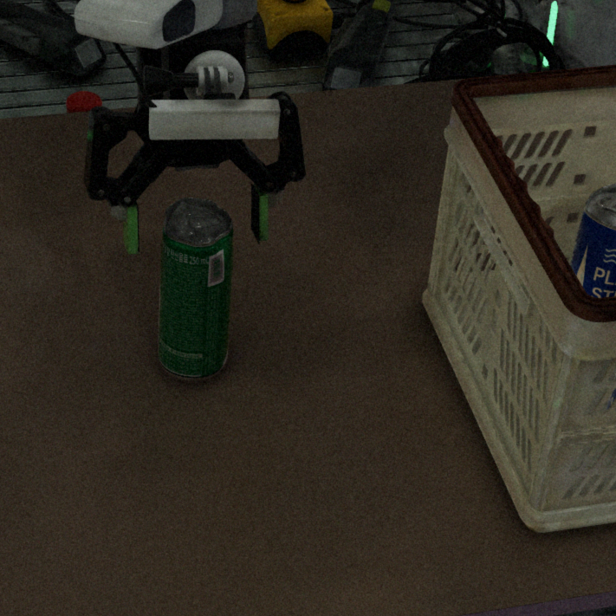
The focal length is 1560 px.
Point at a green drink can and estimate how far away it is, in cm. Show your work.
Pixel: (208, 320)
Endpoints: (193, 381), (198, 198)
Size in pixels = sqrt((198 - 193)**2 + (381 - 198)**2) = 183 px
Real size ~ 13.9 cm
Depth = focal length * real size / size in pixels = 1560 * 13.9 / 183 = 118.5 cm
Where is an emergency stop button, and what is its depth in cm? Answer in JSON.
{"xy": [291, 1], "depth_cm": 172.8}
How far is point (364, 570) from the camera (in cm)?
102.8
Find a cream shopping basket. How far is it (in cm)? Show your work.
Pixel: (556, 448)
Endpoints: (553, 70), (553, 530)
Size in pixels = 530 - 70 = 460 px
Real size ~ 32.6 cm
Depth = focal length * real size / size in pixels = 1560 * 32.6 / 460 = 110.6 cm
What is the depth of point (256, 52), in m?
1.748
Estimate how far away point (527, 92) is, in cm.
112.7
